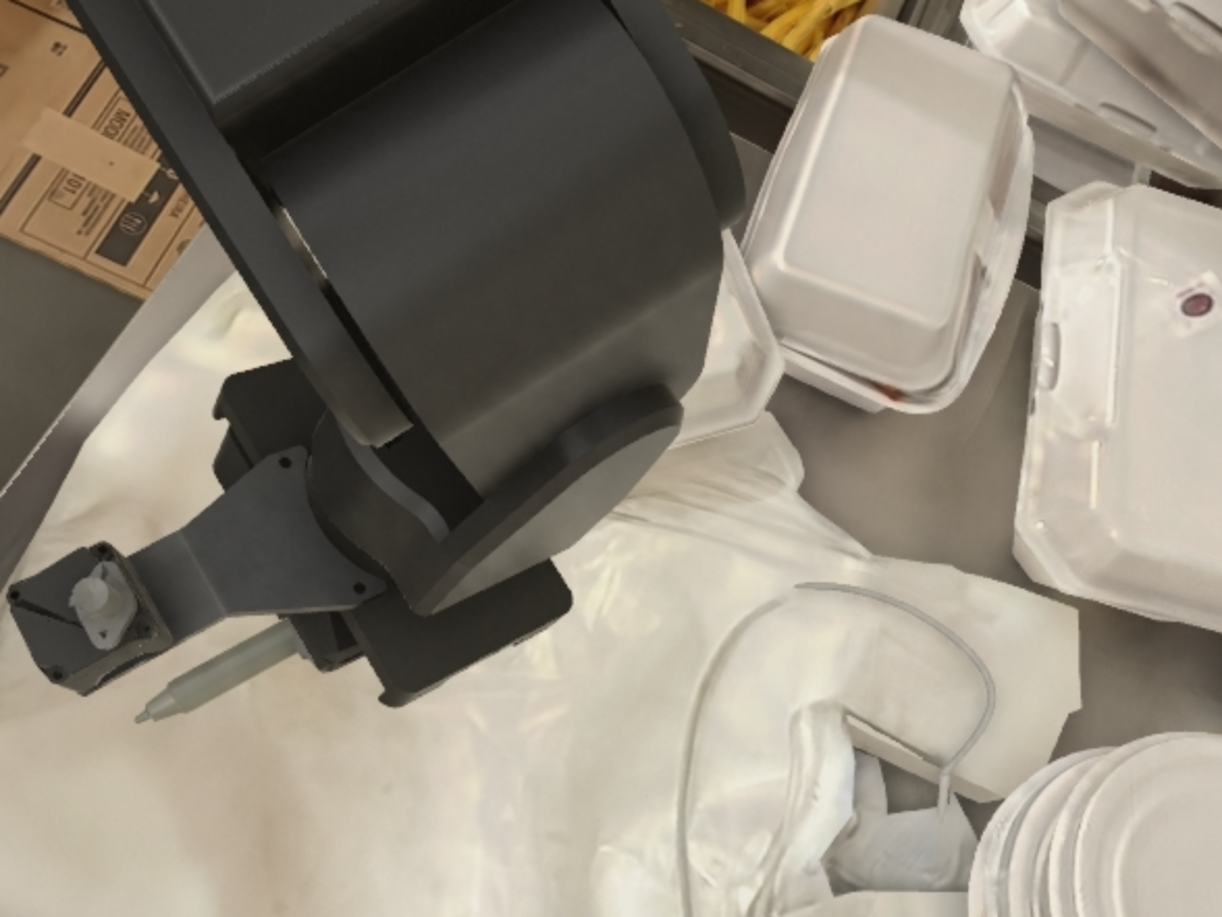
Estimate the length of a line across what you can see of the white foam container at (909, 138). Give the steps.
Real size ≈ 19.2 cm
Edge pixels: (827, 392), (958, 43)
Size in pixels = √((958 - 827)² + (392 - 43)²) = 373 px
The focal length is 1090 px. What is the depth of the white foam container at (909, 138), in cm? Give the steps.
Depth = focal length × real size / size in pixels = 1090 × 19.2 / 373 = 56.1 cm
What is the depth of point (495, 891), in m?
0.421
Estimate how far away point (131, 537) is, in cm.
45.5
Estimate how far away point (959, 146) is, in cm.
53.1
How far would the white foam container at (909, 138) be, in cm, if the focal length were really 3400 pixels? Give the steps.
Depth = focal length × real size / size in pixels = 3400 × 19.2 / 373 = 175.0 cm
